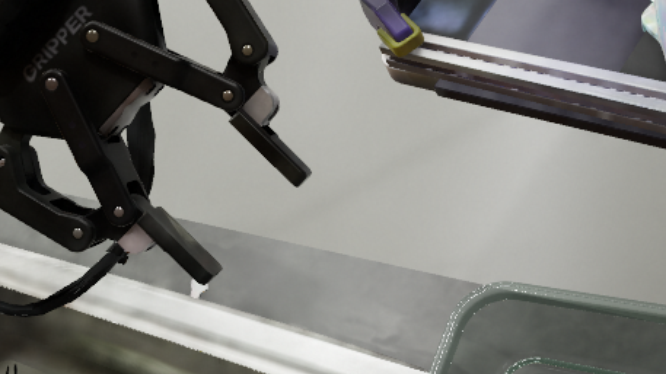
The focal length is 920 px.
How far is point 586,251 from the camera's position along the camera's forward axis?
1.535 metres

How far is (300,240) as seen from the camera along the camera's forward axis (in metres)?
1.800

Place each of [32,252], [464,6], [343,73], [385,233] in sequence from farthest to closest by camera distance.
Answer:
[343,73], [385,233], [464,6], [32,252]

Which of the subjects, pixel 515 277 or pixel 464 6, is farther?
pixel 515 277

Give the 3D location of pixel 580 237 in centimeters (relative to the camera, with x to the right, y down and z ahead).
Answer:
(41.1, 8.4, 155.5)

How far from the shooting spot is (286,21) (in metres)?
2.276

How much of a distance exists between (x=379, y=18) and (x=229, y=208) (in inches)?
47.97

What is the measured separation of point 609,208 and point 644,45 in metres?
0.928

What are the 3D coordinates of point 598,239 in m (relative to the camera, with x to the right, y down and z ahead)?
(0.435, 0.086, 1.540)

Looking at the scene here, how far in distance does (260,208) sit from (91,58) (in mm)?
1543

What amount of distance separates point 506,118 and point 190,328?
1.292 m

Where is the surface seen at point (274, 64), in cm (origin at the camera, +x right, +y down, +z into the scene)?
(-13.9, -29.1, 218.5)

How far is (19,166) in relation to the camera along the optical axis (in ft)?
1.216

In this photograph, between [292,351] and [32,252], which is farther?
[32,252]

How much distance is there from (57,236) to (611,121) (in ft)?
1.419

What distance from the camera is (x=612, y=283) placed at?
1480 millimetres

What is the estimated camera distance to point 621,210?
1.557 meters

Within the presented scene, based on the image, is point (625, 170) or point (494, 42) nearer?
point (494, 42)

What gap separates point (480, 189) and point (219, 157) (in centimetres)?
63.4

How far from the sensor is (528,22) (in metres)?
0.761

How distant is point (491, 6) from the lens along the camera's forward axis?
2.600 feet

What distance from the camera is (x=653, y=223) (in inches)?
59.76

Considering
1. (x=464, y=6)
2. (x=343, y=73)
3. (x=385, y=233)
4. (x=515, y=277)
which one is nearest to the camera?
(x=464, y=6)
